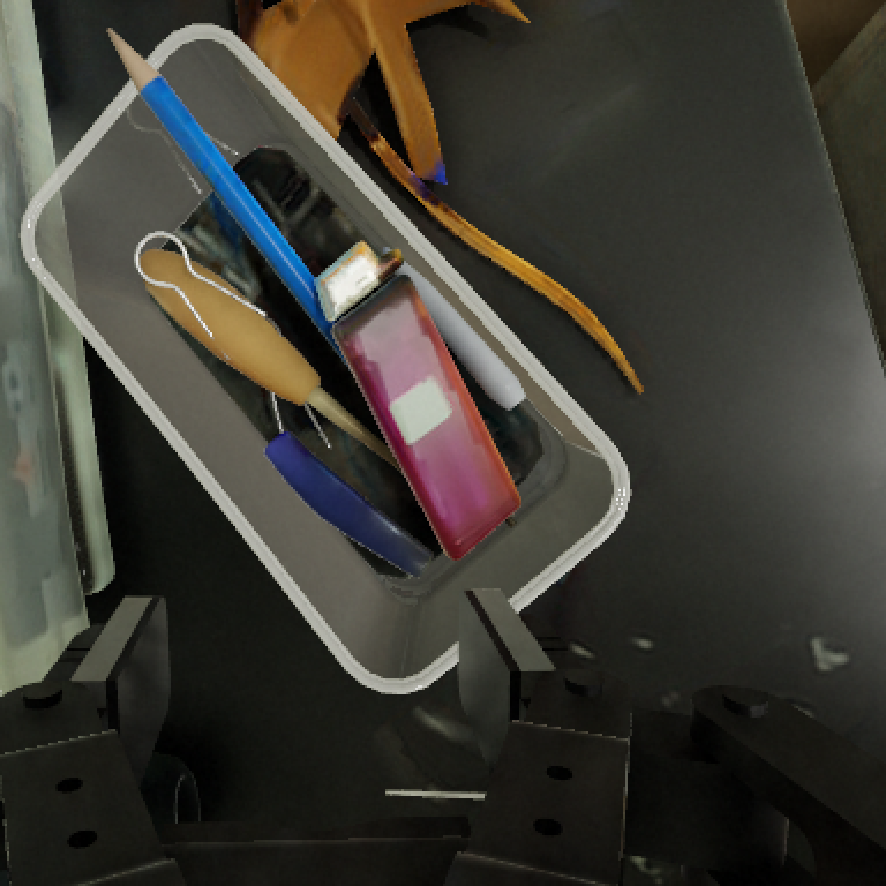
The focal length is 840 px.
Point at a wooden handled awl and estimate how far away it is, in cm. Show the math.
Pixel: (301, 384)
Opposite edges: (256, 382), (288, 340)
Size in the image = √((288 − 256)² + (382 − 340)²) = 53 px
Real size ≈ 1.5 cm
Distance = focal length × real size ÷ size in the image = 840 × 1.5 ÷ 53 = 23.8 cm
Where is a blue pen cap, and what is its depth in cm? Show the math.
Pixel: (338, 492)
Opposite edges: (269, 443), (421, 573)
Size in the image = √((421 − 269)² + (573 − 443)²) = 200 px
Real size ≈ 5.5 cm
Distance = focal length × real size ÷ size in the image = 840 × 5.5 ÷ 200 = 23.1 cm
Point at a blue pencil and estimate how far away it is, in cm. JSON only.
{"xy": [167, 104], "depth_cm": 20.1}
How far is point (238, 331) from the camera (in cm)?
22.9
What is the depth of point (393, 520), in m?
0.23
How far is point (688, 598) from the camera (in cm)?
23.2
